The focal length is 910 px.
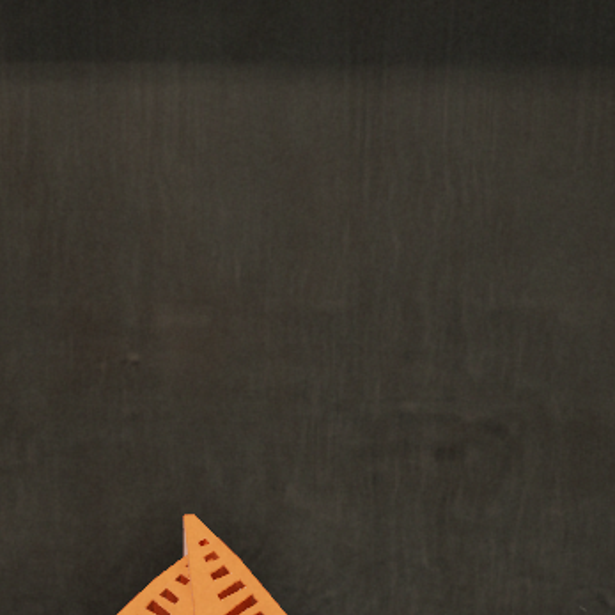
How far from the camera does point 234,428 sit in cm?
14.8

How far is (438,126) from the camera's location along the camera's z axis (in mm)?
148

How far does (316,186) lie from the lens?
0.479 ft

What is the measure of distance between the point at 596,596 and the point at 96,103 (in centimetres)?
11.8

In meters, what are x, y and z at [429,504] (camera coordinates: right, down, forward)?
(0.020, 0.033, 0.155)

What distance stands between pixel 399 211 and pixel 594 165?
32mm

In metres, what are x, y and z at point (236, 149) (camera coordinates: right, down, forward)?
(-0.011, -0.024, 0.143)

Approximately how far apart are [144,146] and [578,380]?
81 mm

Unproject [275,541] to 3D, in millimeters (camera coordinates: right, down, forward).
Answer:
(-5, 39, 151)

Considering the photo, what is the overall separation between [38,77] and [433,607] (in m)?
0.108

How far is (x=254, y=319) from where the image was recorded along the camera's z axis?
0.480ft

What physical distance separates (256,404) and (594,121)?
0.070m

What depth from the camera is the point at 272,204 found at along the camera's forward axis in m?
0.145

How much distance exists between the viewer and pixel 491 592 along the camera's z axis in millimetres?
159

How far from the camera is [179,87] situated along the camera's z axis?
141mm

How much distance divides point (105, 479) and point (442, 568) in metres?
0.059

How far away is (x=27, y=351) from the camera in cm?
14.0

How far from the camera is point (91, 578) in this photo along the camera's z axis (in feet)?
0.479
